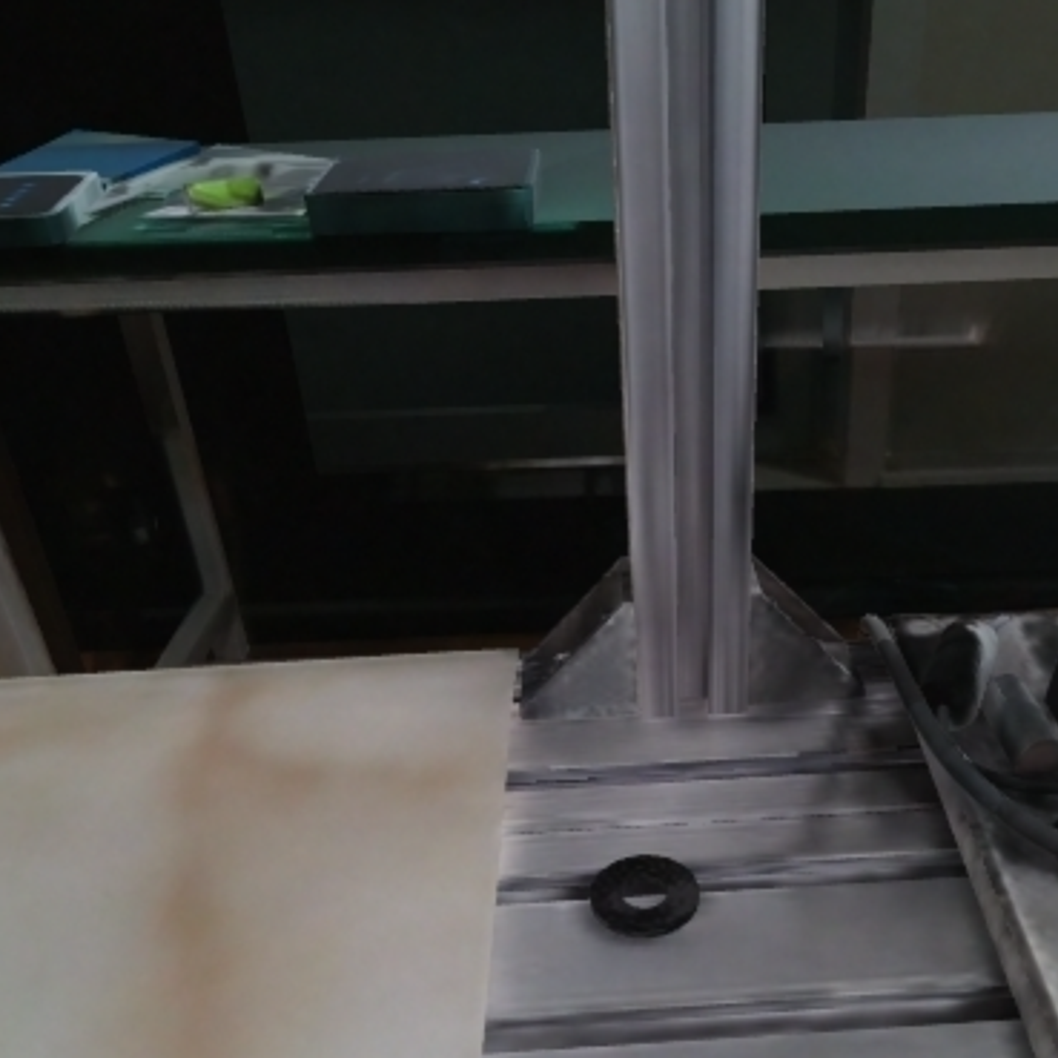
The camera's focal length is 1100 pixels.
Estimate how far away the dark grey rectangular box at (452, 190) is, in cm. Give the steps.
True span ~ 18.9 cm
Edge pixels: (304, 194), (541, 189)
Apparent span = sqrt((541 - 304)**2 + (194 - 189)**2) = 237 px
Depth = focal length * true span / apparent span = 1100 * 18.9 / 237 = 87.7 cm
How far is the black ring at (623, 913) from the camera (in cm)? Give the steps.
True span ~ 2.4 cm
Edge pixels: (591, 896), (699, 896)
Apparent span = 699 - 591 = 108 px
Depth = focal length * true span / apparent span = 1100 * 2.4 / 108 = 24.4 cm
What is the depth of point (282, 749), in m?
0.289
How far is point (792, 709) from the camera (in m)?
0.303
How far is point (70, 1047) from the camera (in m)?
0.213
